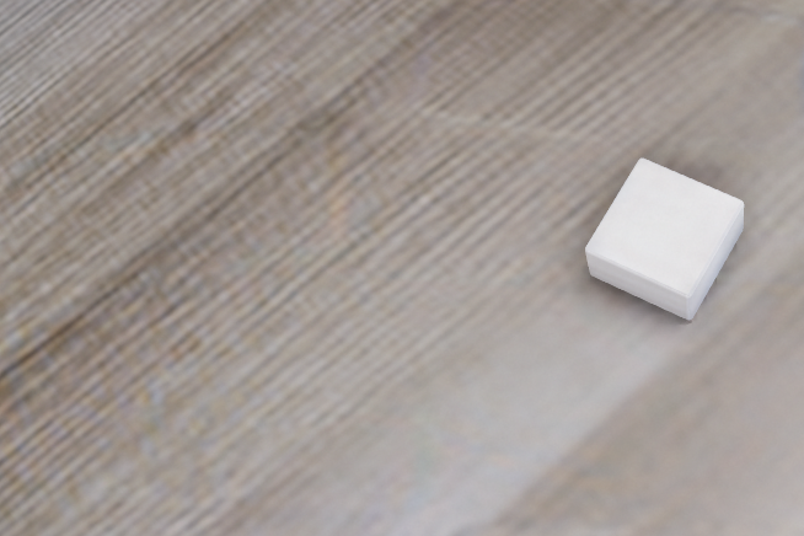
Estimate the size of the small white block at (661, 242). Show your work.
True span ≈ 3.2 cm
Opposite edges: (635, 296), (693, 179)
Span in the image = sqrt((693 - 635)^2 + (296 - 179)^2) = 131 px
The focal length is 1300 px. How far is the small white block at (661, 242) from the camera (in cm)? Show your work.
Depth = focal length * true span / span in the image = 1300 * 3.2 / 131 = 31.8 cm
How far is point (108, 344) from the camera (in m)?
0.34
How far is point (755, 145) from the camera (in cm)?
34.4
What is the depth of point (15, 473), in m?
0.33
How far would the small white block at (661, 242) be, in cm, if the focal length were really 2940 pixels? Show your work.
Depth = focal length * true span / span in the image = 2940 * 3.2 / 131 = 71.8 cm
